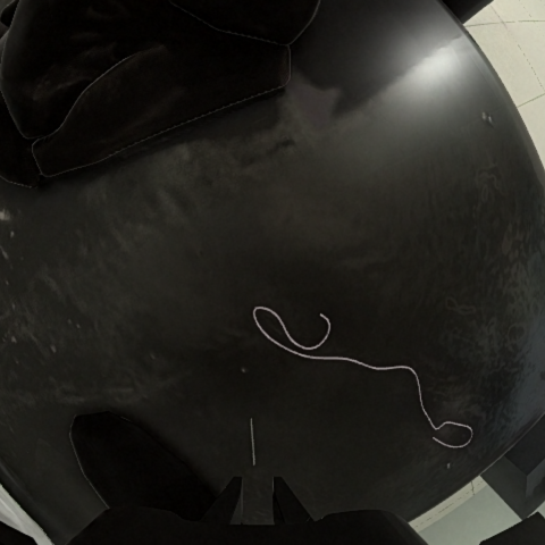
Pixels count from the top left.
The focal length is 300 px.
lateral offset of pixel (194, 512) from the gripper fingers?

44 mm to the left

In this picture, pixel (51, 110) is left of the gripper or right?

left

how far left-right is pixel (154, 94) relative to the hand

51 mm to the left

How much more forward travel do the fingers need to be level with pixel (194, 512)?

33 mm

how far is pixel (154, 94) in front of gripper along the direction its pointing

22 mm

